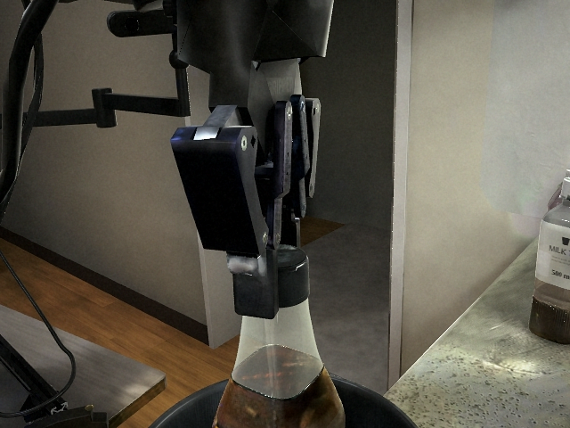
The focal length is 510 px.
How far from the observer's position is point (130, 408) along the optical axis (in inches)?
25.78

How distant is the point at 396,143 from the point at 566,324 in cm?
78.1

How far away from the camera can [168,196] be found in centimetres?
215.8

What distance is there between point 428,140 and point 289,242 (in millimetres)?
1114

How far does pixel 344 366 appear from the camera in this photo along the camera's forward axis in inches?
81.71

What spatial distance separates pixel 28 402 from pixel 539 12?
1.165m

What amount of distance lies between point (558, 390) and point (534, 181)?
69.6 centimetres

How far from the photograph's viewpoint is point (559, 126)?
1104 mm

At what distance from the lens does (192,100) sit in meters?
1.905

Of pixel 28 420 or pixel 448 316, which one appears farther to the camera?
pixel 448 316

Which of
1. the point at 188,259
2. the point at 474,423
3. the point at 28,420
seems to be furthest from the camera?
the point at 188,259

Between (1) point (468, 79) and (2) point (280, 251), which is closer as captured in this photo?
(2) point (280, 251)

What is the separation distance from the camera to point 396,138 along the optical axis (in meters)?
1.360

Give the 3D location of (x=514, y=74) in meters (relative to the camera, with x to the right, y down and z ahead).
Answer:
(0.513, -0.312, 1.136)

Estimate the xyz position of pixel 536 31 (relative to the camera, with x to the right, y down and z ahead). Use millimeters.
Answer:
(537, -389, 1084)

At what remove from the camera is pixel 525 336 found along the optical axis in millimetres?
696

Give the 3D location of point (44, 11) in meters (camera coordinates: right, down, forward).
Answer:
(-0.062, -0.052, 0.131)

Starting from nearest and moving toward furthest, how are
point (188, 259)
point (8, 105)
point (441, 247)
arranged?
point (8, 105), point (441, 247), point (188, 259)

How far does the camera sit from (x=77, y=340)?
0.800 meters

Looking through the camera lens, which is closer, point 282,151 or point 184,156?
point 184,156

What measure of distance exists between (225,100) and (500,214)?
46.22 inches

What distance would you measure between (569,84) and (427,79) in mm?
320

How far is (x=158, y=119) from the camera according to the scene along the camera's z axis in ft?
6.737
